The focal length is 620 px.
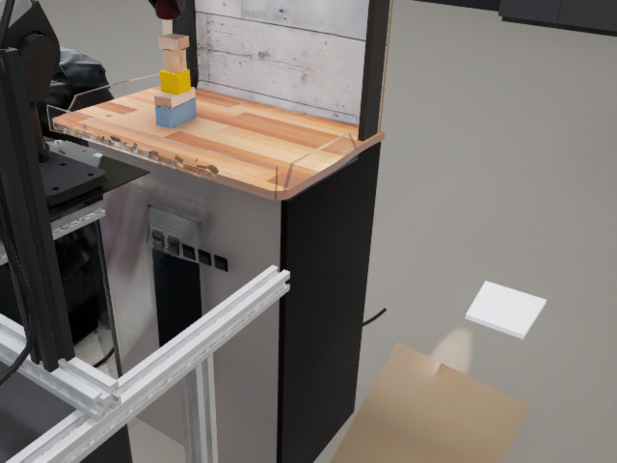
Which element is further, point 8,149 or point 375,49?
point 375,49

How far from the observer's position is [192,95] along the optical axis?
874 millimetres

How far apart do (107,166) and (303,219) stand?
9.17 inches

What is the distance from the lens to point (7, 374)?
0.35 m

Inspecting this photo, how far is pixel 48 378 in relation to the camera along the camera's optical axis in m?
0.41

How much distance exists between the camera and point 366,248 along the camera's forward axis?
952mm

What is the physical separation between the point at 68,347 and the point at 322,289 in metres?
0.49

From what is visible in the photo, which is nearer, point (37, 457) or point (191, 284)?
point (37, 457)

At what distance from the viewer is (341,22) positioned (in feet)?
2.74

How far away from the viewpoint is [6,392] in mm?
498

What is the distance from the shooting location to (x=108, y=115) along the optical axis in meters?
0.89

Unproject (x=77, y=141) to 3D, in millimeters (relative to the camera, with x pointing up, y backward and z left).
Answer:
(159, -1092, 407)

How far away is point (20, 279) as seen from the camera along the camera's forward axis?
1.138 feet

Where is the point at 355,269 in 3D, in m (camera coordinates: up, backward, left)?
(-0.058, -0.937, -0.071)

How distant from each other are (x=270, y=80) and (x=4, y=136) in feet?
2.13

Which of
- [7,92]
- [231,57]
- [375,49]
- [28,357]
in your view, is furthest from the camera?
[231,57]

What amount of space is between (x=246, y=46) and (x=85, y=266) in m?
0.58
